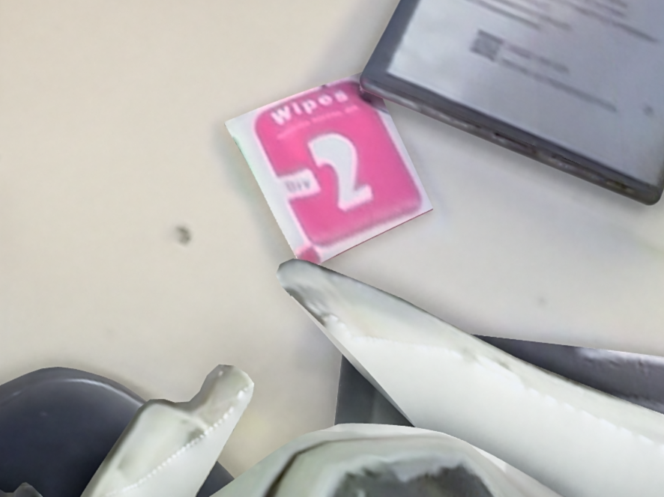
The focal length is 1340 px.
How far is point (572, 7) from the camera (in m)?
0.274
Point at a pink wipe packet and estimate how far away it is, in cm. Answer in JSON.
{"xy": [297, 149], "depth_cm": 26.1}
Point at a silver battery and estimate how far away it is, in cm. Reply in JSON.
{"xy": [578, 39], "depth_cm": 27.1}
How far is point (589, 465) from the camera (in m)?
0.224
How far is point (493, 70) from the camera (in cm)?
26.6
